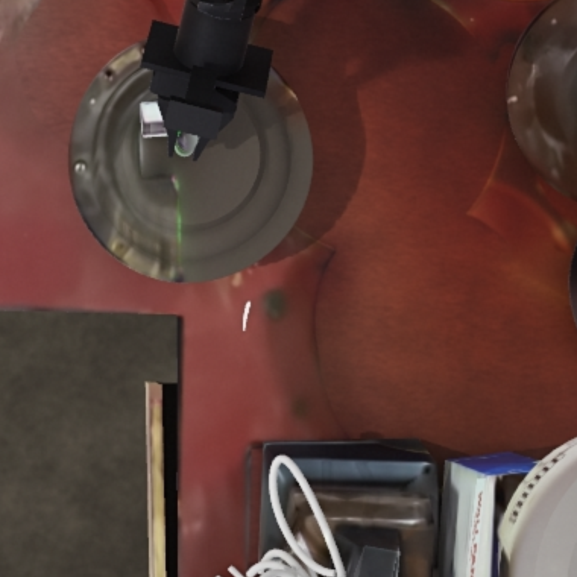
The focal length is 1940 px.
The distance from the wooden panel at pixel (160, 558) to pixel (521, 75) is 0.6 meters.
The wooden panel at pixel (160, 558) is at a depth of 1.8 meters.
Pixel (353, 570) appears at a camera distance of 1.6 meters.
